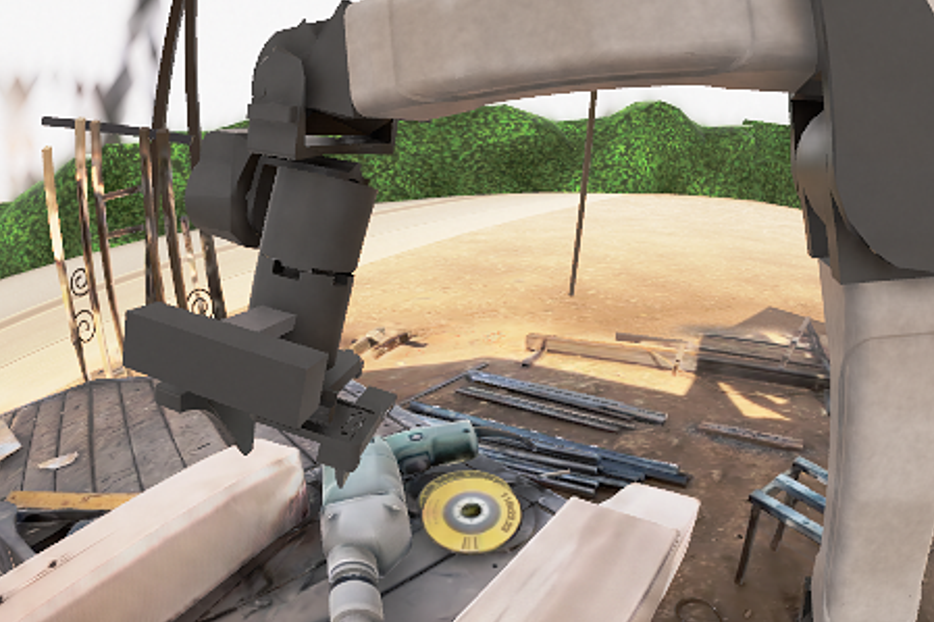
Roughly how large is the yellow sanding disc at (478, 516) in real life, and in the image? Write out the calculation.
Actual span ≈ 10.8 cm
Edge pixels: (420, 516), (523, 516)
Span in the image = 523 - 420 = 103 px
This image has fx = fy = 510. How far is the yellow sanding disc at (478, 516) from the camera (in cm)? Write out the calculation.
Distance from the camera = focal length × actual span / span in the image = 510 × 10.8 / 103 = 53.5 cm
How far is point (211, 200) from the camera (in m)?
0.244
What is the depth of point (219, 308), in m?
1.567
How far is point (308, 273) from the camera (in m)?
0.237
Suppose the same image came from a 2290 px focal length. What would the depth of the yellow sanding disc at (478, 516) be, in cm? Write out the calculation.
Distance from the camera = focal length × actual span / span in the image = 2290 × 10.8 / 103 = 240.1 cm
